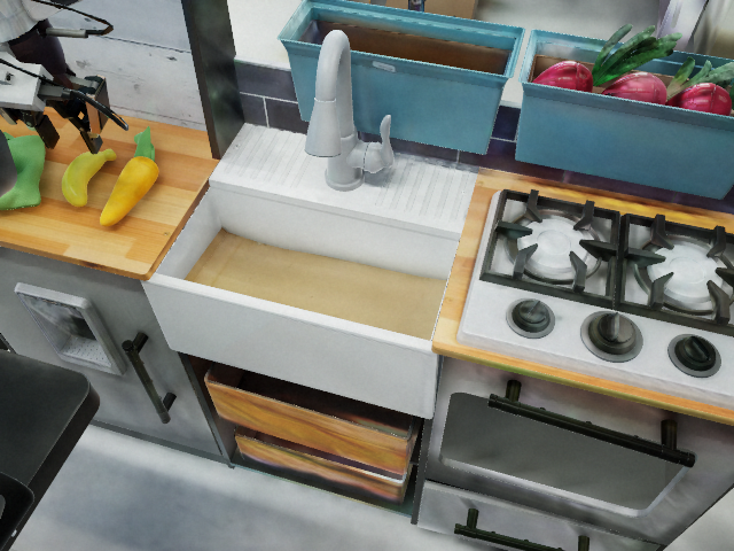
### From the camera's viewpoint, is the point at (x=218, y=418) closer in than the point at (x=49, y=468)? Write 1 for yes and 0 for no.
0

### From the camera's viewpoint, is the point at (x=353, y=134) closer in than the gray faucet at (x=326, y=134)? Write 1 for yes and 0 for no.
0

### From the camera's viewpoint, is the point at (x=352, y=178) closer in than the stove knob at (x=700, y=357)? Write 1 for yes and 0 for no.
0

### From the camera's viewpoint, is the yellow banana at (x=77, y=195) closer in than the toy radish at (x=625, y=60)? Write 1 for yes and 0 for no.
0

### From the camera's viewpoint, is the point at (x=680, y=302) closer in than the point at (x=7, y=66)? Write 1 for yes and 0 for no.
0

